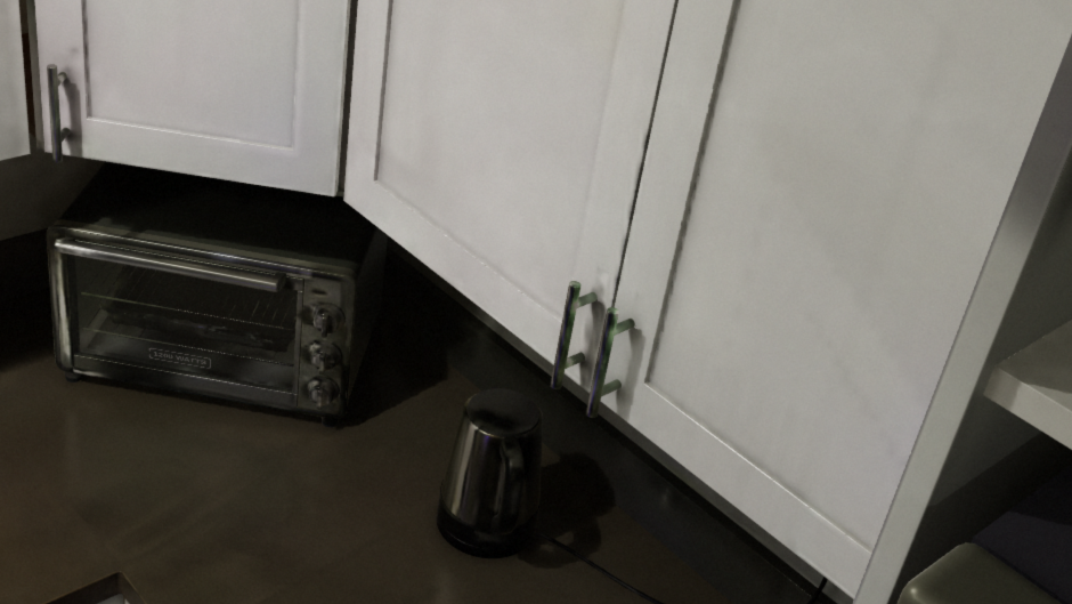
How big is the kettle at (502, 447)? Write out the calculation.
True span ≈ 18.5 cm
Endpoints: (481, 527), (518, 391)
Apparent span = sqrt((518 - 481)^2 + (527 - 391)^2) = 141 px
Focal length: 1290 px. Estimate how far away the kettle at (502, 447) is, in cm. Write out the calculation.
Distance from the camera = focal length * true span / apparent span = 1290 * 18.5 / 141 = 169.3 cm
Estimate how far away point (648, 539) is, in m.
1.807
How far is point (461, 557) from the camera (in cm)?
173.5
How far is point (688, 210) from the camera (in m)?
1.182
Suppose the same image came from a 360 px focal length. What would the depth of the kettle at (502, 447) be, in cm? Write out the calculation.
Distance from the camera = focal length * true span / apparent span = 360 * 18.5 / 141 = 47.2 cm
